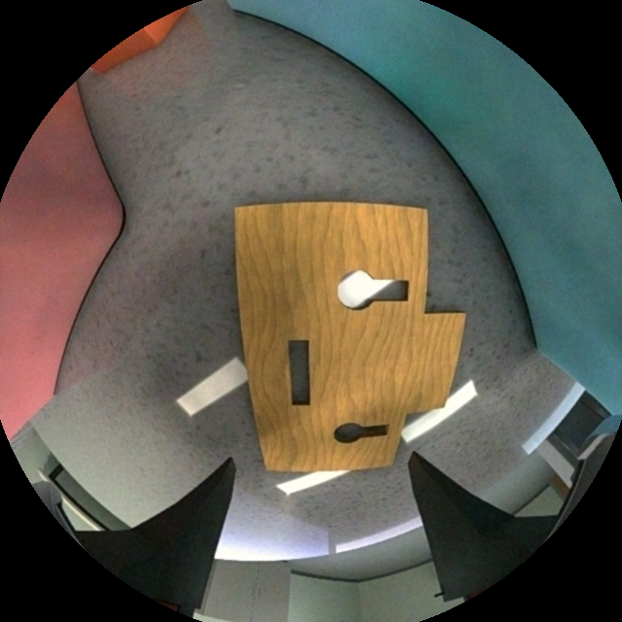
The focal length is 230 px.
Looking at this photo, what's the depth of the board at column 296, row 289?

0.081 m

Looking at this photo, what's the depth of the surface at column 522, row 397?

0.101 m

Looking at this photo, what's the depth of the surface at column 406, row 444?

0.106 m

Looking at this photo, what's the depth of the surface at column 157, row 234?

0.079 m

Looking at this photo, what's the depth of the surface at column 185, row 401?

0.099 m

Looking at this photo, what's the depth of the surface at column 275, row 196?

0.077 m

